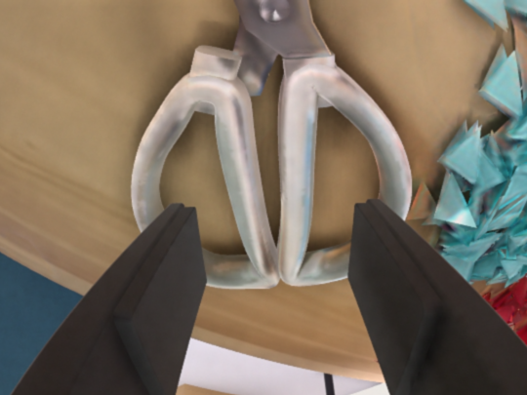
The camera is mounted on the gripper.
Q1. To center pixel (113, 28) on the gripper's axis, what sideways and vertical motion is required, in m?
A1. It's 0.043 m left and 0.060 m up in the gripper's frame.

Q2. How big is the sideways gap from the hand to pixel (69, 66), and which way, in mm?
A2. It's 61 mm left.

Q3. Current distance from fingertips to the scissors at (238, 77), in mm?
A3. The scissors at (238, 77) is 44 mm away.

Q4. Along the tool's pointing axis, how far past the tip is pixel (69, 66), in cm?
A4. 1.3 cm from the fingertips.

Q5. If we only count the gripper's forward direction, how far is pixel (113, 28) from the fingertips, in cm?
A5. Pixel (113, 28): 1.0 cm.

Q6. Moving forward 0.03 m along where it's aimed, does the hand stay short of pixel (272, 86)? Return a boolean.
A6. False

